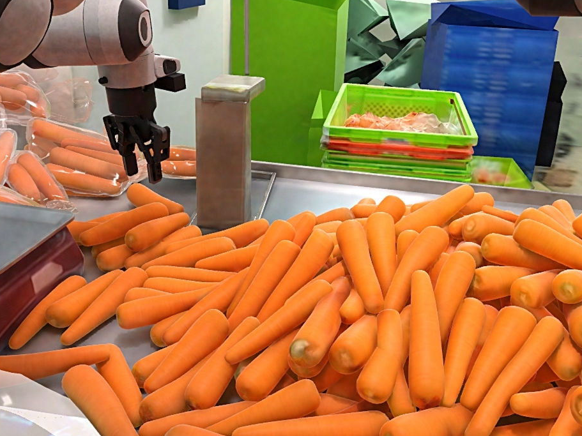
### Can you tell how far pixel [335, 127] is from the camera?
1.63m

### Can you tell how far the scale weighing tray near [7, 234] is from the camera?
1.01m

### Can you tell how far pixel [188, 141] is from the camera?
2.52m

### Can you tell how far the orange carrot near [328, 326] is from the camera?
0.77m

